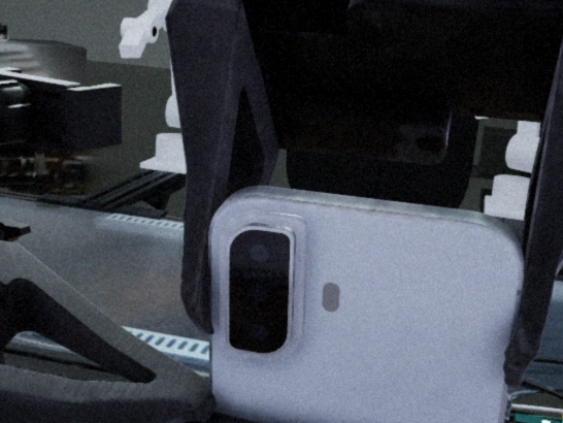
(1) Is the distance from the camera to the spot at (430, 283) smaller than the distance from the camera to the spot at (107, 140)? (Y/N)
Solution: Y
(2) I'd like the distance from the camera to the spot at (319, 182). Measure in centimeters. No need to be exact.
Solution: about 209 cm
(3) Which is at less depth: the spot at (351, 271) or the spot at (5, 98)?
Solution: the spot at (351, 271)
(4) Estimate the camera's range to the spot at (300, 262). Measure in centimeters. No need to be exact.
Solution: about 19 cm
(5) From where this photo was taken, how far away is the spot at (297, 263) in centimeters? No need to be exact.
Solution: about 19 cm
